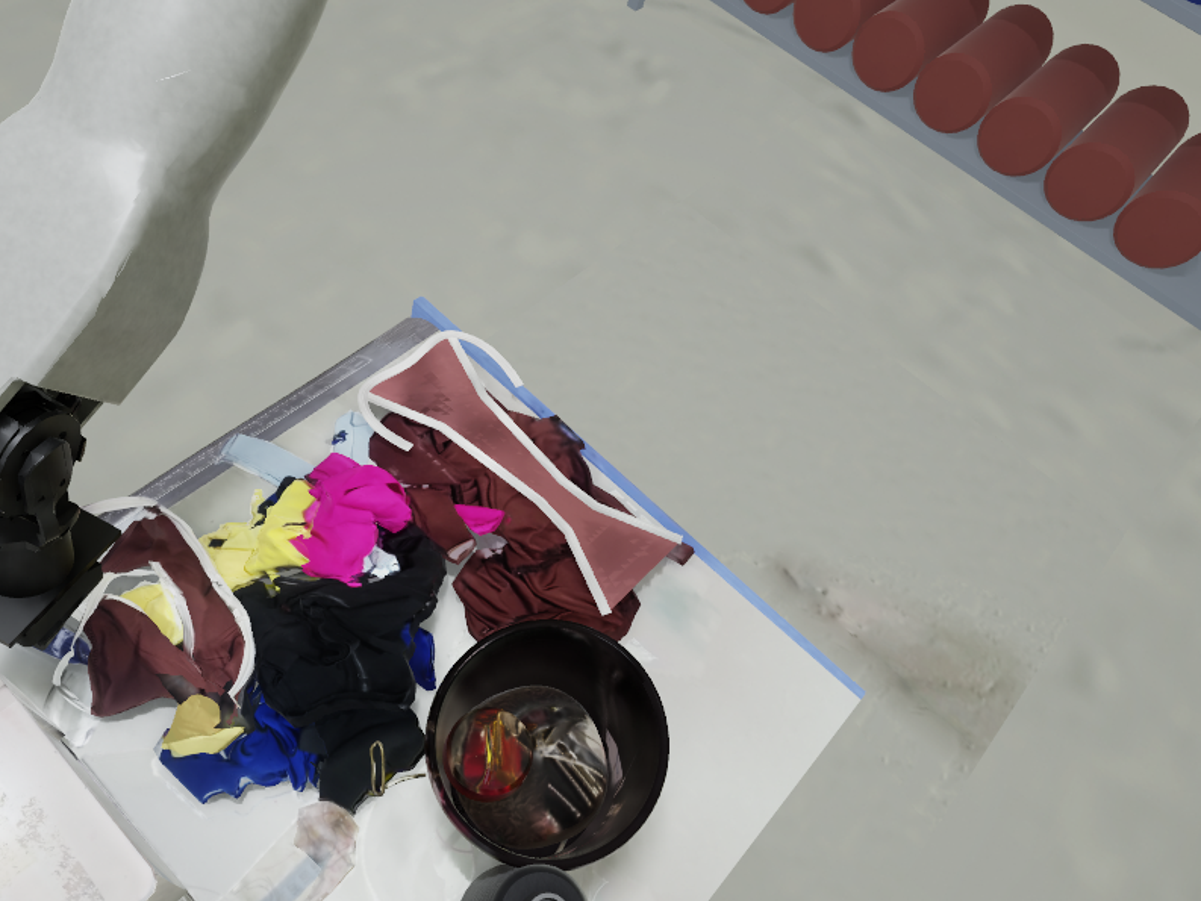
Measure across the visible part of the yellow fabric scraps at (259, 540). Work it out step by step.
Actual size ≈ 9.8 cm
Endpoints: (216, 568), (319, 503)
Size in pixels = sqrt((319 - 216)^2 + (568 - 503)^2) = 122 px
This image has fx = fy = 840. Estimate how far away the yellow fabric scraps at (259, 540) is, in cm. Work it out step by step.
Depth = focal length * actual size / size in pixels = 840 * 9.8 / 122 = 67.5 cm
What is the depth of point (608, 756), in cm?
63.1
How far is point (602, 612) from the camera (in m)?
0.680
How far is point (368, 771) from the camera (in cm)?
60.3
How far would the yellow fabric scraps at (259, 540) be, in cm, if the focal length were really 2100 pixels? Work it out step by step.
Depth = focal length * actual size / size in pixels = 2100 * 9.8 / 122 = 168.7 cm
